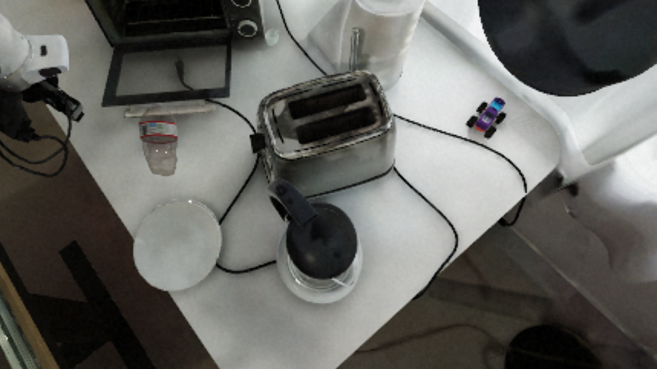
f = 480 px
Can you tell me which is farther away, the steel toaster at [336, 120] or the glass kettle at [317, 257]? The steel toaster.
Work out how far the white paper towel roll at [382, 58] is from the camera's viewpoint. 886 millimeters.
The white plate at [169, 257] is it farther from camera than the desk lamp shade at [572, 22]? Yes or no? Yes.
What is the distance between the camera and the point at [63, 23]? 1075 millimeters.
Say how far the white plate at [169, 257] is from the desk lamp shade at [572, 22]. 761 millimeters.
